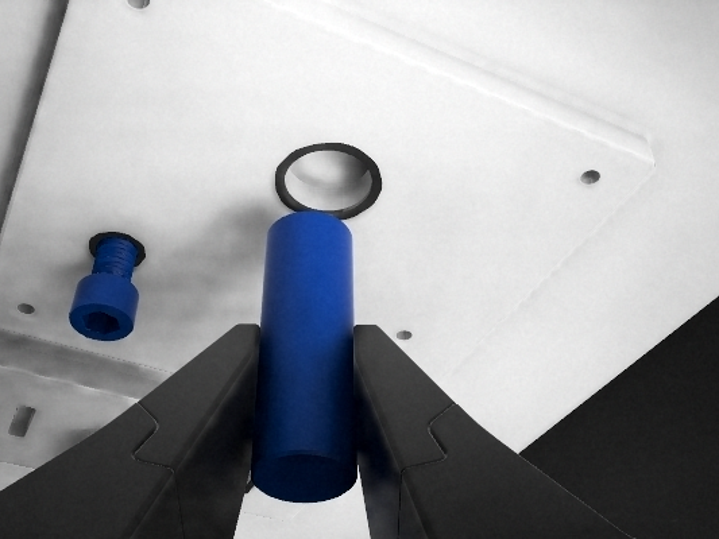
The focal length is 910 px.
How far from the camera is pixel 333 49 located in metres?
0.154

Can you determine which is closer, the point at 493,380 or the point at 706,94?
the point at 706,94

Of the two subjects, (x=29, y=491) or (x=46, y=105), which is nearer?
(x=29, y=491)

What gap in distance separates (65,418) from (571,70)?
0.159m

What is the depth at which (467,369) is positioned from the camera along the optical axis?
9.52 inches

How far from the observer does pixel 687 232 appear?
202 mm

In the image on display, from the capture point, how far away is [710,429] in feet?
0.913

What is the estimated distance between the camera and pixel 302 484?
13.8cm

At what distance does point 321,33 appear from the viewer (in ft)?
0.498

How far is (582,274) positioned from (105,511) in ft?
0.478

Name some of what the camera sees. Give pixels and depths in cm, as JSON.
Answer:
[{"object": "blue bolt", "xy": [100, 305], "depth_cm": 17.6}, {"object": "blue cylinder", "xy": [316, 437], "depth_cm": 13.3}]

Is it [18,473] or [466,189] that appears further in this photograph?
[18,473]

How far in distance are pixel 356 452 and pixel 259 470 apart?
0.015 metres

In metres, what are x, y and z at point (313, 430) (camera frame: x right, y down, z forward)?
(-0.007, 0.024, 0.134)

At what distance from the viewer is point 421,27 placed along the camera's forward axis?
0.161m

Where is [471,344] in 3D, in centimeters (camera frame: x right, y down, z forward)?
(2.7, 1.8, 21.9)

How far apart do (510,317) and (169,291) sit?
8.3cm

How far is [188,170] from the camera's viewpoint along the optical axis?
175 millimetres
